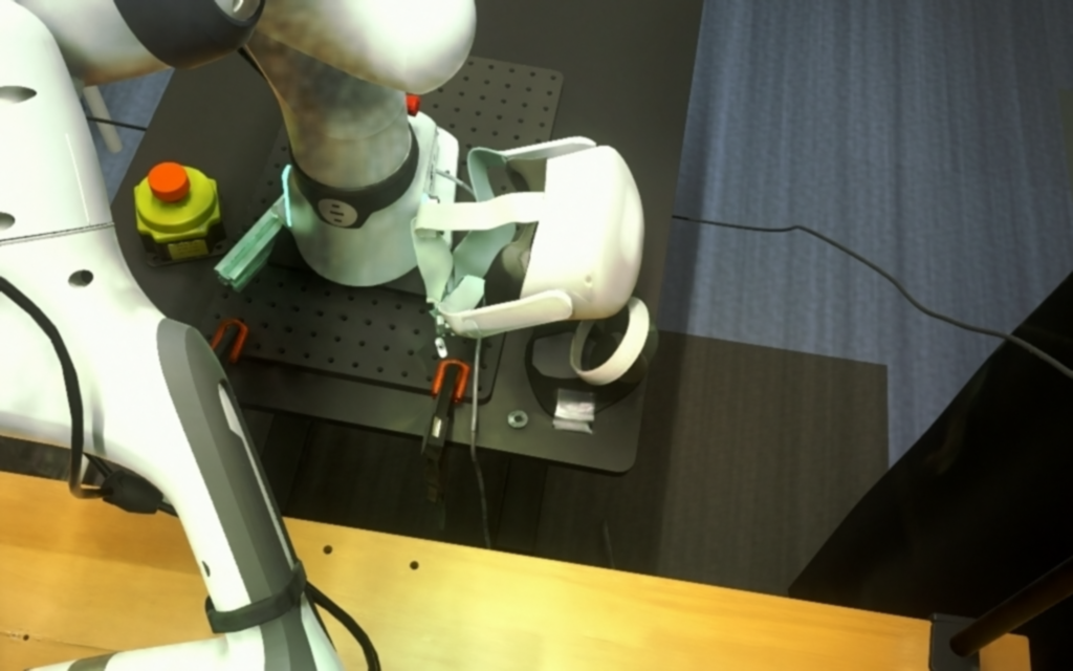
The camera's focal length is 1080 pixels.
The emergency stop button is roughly 8.8 cm across.
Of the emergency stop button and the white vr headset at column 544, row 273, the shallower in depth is the white vr headset.
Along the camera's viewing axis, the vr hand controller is 98.9 cm out.
